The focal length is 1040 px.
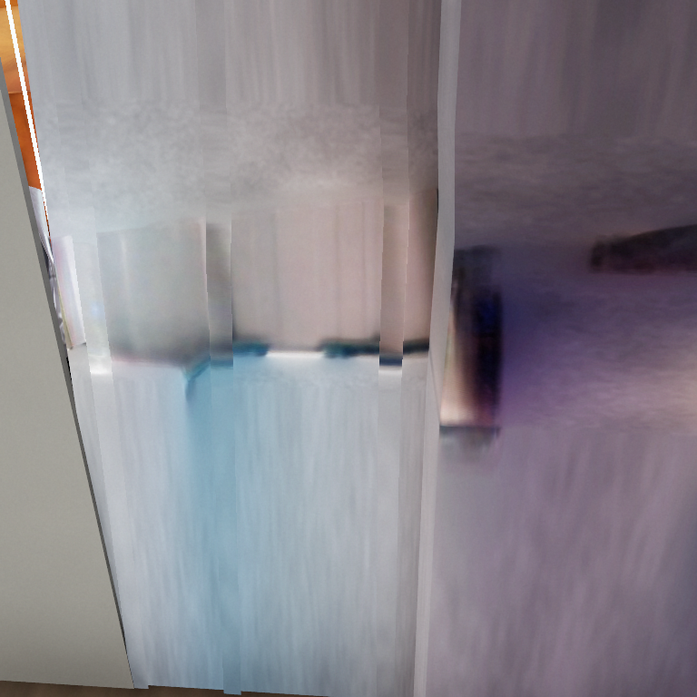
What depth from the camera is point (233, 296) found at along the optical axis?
4.745 ft

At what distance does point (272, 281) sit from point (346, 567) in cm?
58.0

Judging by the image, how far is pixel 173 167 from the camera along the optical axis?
1.33 meters

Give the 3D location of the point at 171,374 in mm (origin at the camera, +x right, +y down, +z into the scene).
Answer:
(-262, 38, 1542)

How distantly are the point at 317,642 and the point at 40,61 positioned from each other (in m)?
1.12

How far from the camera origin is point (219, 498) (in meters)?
1.68

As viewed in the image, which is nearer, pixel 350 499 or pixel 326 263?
pixel 326 263

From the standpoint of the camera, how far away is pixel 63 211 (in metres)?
1.39

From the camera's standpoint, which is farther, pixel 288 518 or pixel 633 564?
pixel 288 518

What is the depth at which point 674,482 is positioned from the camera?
1490mm

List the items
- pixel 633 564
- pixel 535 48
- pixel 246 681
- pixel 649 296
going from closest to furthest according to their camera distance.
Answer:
pixel 535 48, pixel 649 296, pixel 633 564, pixel 246 681

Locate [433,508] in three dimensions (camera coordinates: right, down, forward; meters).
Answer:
(0.129, 0.243, 1.577)

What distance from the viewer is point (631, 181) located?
1.22m

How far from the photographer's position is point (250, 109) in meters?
1.28

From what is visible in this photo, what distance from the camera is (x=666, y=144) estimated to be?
118.4 centimetres

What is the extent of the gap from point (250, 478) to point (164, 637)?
0.45m

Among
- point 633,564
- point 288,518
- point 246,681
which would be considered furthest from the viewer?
point 246,681

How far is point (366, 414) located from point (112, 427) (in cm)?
39.3

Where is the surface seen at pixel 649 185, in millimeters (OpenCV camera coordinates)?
(352, -191, 1218)

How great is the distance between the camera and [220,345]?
1.49 m

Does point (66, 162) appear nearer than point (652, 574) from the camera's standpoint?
Yes

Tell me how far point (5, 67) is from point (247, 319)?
1.08 meters

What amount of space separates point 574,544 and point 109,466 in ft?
2.41
